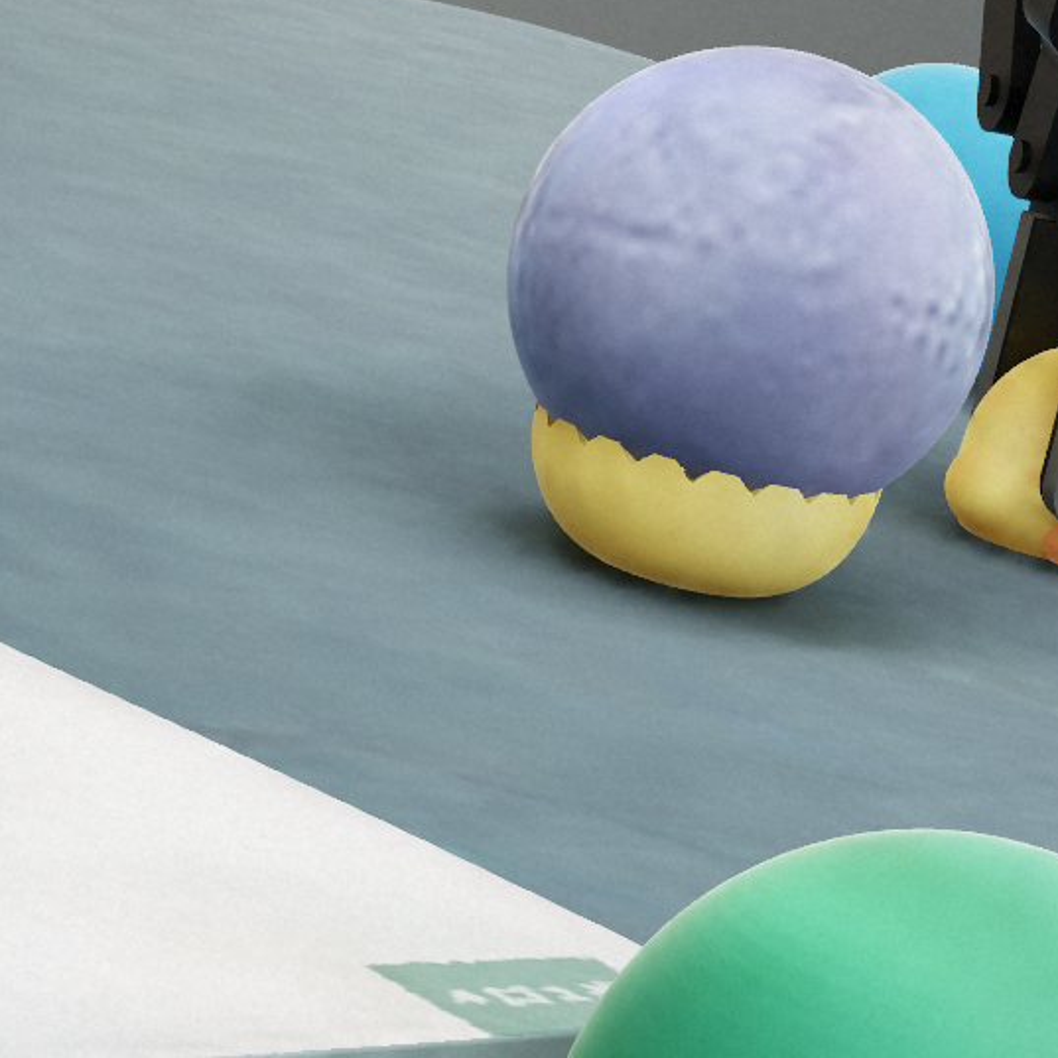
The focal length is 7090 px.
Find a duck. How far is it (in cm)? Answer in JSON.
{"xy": [995, 483], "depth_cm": 100.0}
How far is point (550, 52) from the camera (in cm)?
139.3
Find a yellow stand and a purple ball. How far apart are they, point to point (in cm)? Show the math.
Yellow stand: pixel (690, 550), depth ≈ 91.1 cm
Purple ball: pixel (716, 259), depth ≈ 89.7 cm
Difference in the image plane ≈ 3.8 cm
Depth difference = 91.1 − 89.7 = 1.4 cm
Distance = √(difference in the image plane² + depth difference²) = √(3.8² + 1.4²) = 4.0 cm
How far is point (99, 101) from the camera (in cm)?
119.6
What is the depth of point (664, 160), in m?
0.90
